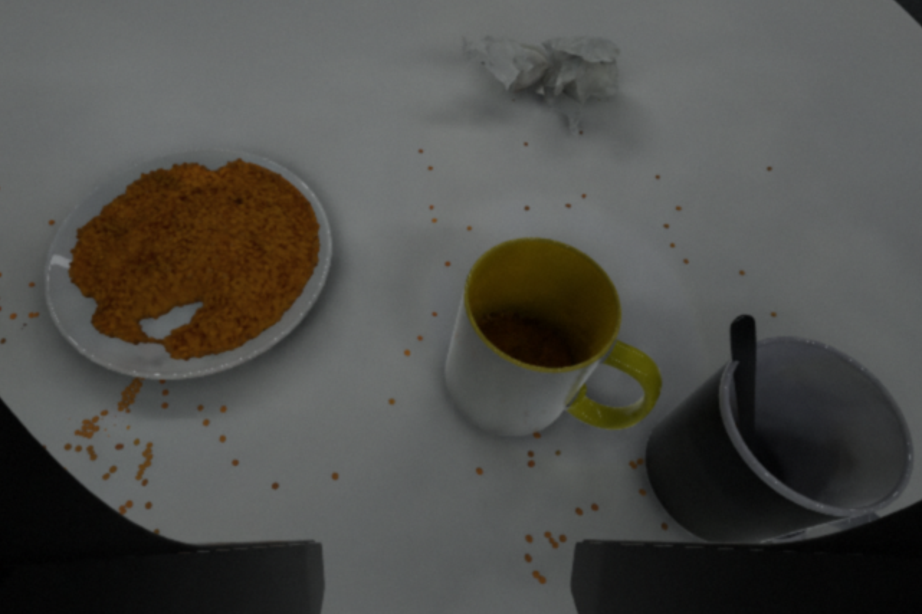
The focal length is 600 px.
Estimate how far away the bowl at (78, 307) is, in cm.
38.3
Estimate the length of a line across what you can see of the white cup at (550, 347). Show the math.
True size ≈ 10.9 cm
Edges: (544, 238), (555, 419)
Size in pixels = sqrt((555 - 544)^2 + (419 - 238)^2) = 181 px
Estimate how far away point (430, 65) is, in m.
0.54
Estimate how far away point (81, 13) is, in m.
0.55
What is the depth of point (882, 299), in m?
0.44
